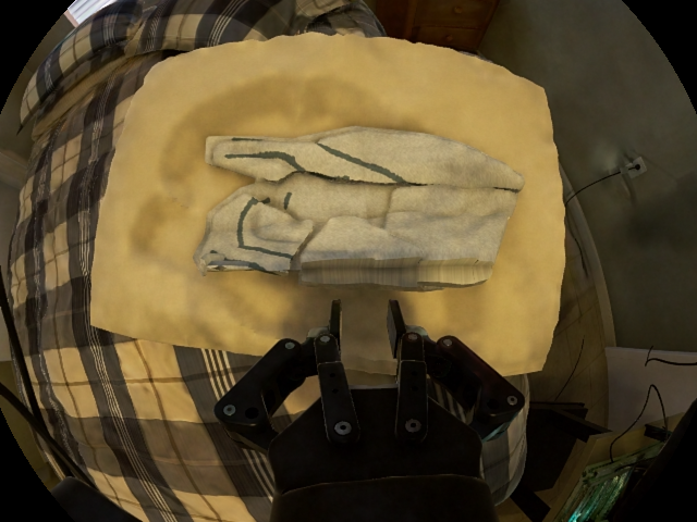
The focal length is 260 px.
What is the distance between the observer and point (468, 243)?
0.217 metres

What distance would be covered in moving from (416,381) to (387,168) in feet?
0.693

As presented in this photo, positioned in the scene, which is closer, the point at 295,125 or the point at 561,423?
the point at 295,125

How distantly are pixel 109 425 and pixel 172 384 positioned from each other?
0.258 meters

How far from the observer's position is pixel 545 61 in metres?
0.793

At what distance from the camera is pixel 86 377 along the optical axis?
0.310m

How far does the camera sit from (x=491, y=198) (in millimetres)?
245

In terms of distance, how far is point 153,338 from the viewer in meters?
0.258

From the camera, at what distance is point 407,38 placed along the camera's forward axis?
100.2cm

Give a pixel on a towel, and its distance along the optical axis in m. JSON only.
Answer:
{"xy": [403, 214], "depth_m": 0.244}

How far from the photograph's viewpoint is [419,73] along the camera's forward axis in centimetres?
27.0

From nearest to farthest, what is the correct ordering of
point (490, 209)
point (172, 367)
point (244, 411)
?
point (244, 411)
point (490, 209)
point (172, 367)

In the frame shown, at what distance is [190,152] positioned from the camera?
0.277 m

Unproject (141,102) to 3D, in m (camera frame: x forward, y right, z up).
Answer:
(0.243, -0.301, 0.230)

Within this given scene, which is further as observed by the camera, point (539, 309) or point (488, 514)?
point (539, 309)

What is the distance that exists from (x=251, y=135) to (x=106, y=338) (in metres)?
0.448

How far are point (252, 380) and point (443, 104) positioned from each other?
34.1 centimetres

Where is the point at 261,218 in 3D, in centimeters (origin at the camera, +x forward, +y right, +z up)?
(26.1, -9.1, 4.5)
